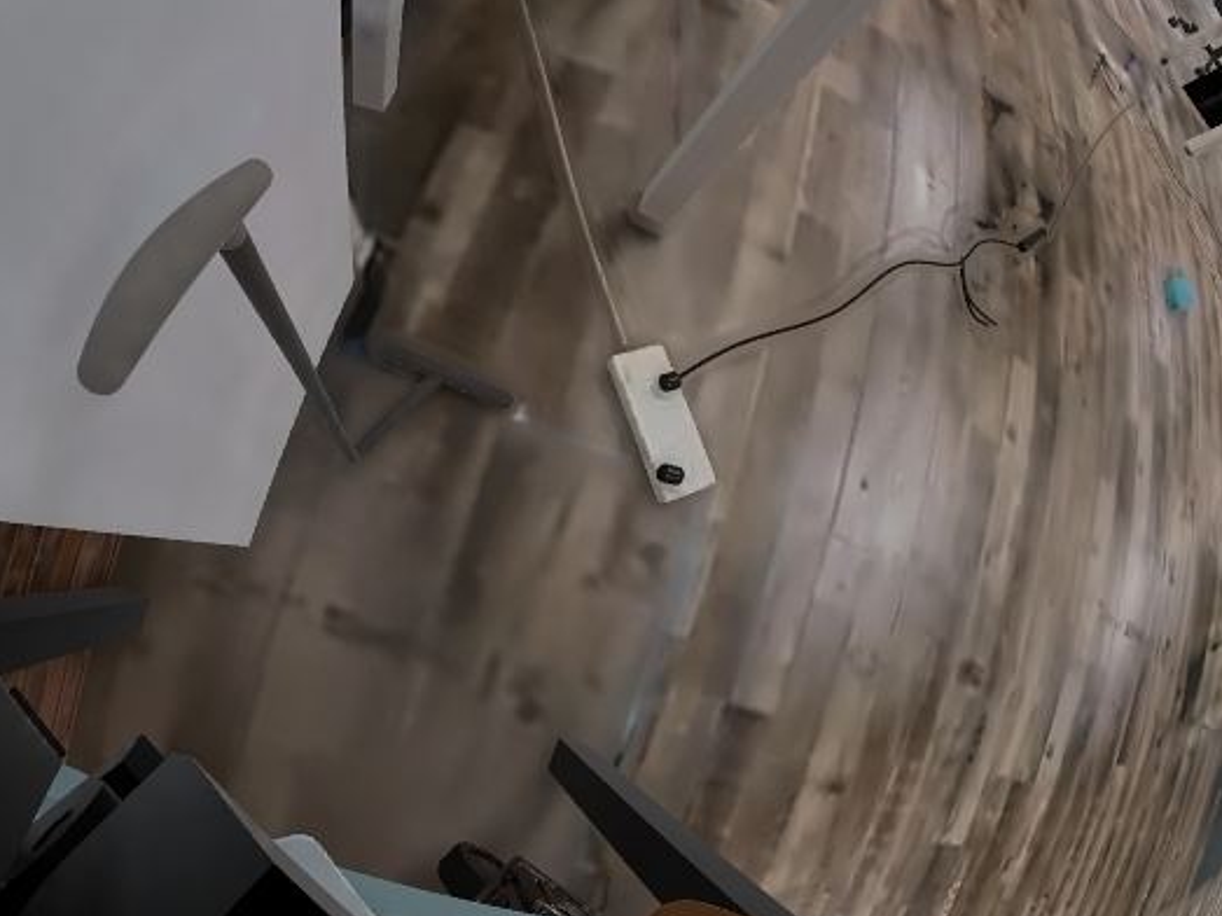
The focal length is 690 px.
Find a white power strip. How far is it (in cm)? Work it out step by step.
Pixel: (657, 391)
Endpoints: (636, 350), (689, 493)
Span in the image = √((689 − 636)² + (493 − 350)²) = 153 px
Real span ≈ 21.9 cm
Distance from the camera = focal length × real span ÷ span in the image = 690 × 21.9 ÷ 153 = 98.8 cm
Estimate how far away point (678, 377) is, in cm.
93.4
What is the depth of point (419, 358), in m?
0.90
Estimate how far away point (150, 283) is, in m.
0.22
